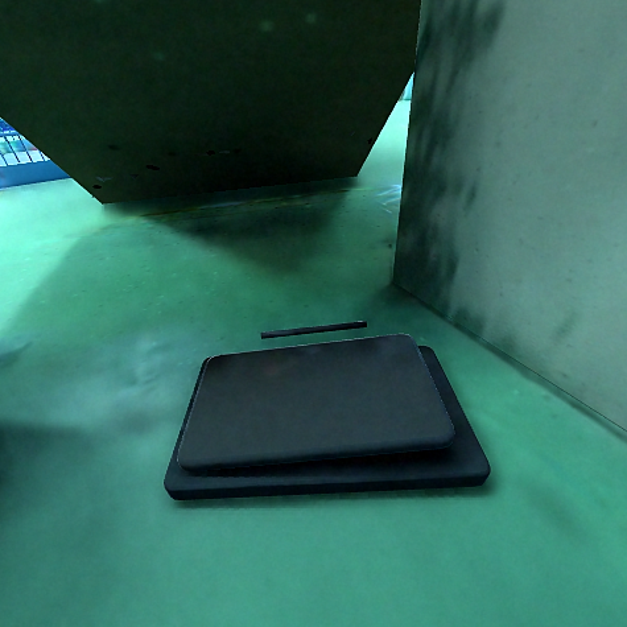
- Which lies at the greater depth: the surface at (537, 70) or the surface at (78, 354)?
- the surface at (78, 354)
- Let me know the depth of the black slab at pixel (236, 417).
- around 184 mm
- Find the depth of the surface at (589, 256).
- around 181 mm
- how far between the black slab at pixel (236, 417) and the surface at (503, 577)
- around 148 mm
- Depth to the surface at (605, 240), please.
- around 172 mm
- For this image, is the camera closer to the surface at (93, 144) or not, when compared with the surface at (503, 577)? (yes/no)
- no
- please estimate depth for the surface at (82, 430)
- around 209 mm
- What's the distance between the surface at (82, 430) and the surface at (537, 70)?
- around 348 mm
